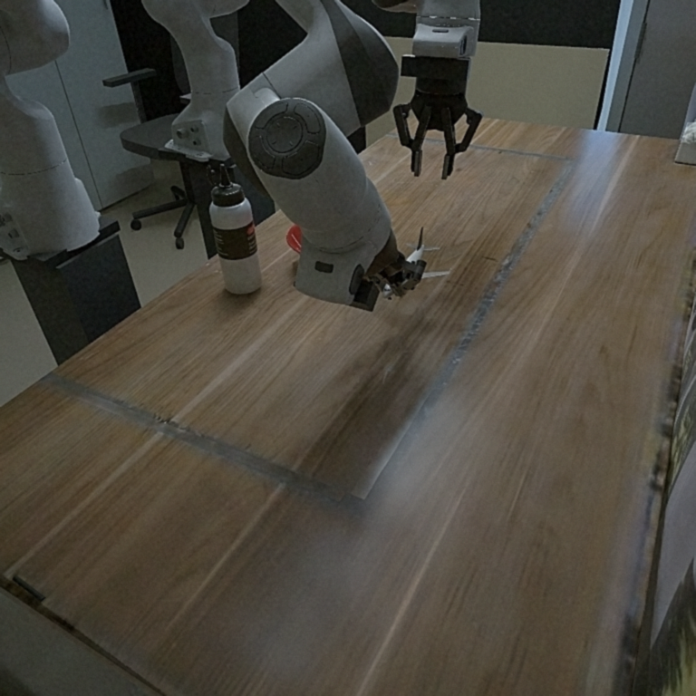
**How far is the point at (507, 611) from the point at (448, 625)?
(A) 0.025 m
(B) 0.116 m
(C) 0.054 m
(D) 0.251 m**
C

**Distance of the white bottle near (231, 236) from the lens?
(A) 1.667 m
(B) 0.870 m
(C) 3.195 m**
B

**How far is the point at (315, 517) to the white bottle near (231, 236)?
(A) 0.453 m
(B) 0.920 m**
A

